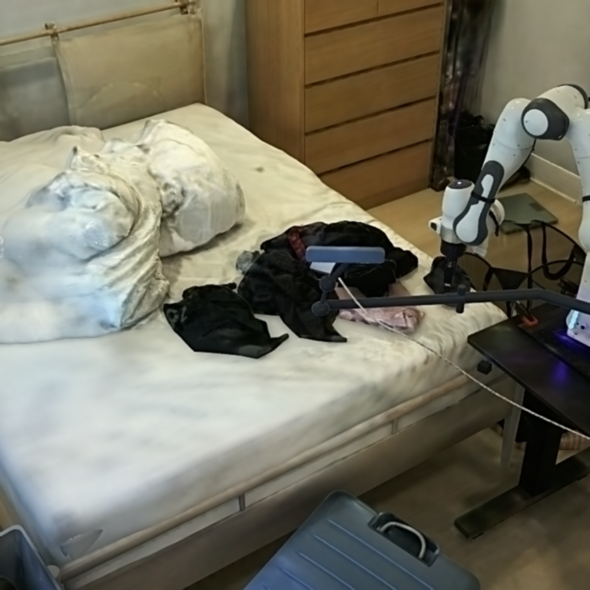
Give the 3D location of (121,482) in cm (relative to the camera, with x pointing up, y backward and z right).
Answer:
(-46.5, -229.7, -43.1)

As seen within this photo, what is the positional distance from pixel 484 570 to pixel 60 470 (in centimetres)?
136.3

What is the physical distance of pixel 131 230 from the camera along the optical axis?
9.509 ft

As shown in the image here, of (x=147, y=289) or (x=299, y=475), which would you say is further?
(x=147, y=289)

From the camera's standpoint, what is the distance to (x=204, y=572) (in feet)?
8.331

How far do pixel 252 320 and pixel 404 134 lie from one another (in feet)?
6.994

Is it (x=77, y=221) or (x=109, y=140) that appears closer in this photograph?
(x=77, y=221)

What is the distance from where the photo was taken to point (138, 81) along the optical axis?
157.17 inches

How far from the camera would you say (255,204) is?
135.25 inches

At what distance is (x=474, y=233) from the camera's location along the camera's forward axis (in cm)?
256.0

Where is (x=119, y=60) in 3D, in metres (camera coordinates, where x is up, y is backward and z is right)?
(0.990, -3.898, -0.741)

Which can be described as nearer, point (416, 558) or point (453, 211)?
point (416, 558)

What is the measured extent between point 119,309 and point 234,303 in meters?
0.349

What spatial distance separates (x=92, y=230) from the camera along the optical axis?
279.8 centimetres

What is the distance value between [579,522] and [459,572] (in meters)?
0.764

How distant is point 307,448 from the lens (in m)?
2.554

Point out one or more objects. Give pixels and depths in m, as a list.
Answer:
- white duvet [90, 253]: 2.797 m

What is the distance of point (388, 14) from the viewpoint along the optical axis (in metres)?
4.233
